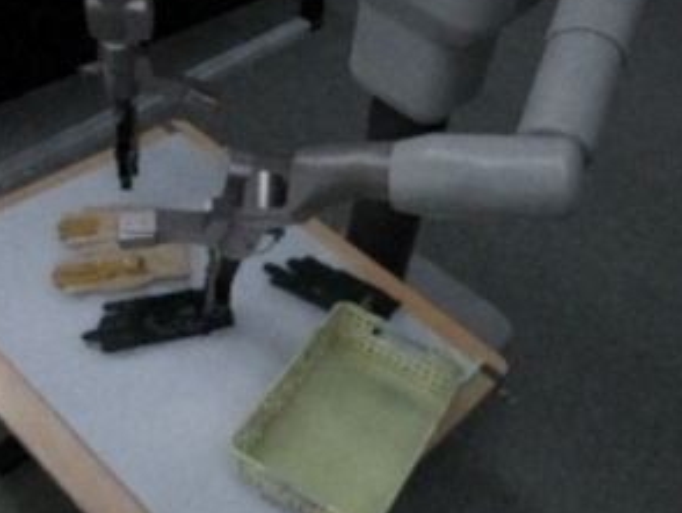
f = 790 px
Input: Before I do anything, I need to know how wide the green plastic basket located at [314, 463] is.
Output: I'd estimate 20.7 cm.
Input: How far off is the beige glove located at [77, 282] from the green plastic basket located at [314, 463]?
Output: I'd say 45.0 cm.
